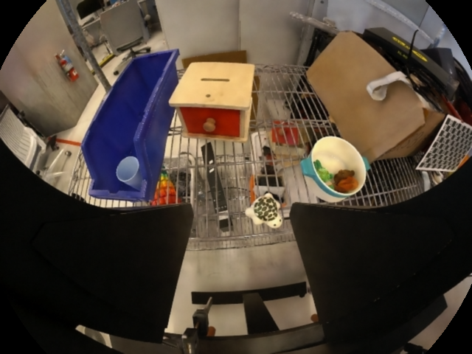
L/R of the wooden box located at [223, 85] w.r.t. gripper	Left.
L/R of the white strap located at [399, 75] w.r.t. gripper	Right.
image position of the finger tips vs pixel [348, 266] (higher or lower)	Higher.
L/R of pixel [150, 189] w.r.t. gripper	Left.
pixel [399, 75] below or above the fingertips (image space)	Above.
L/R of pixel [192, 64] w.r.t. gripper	Left.
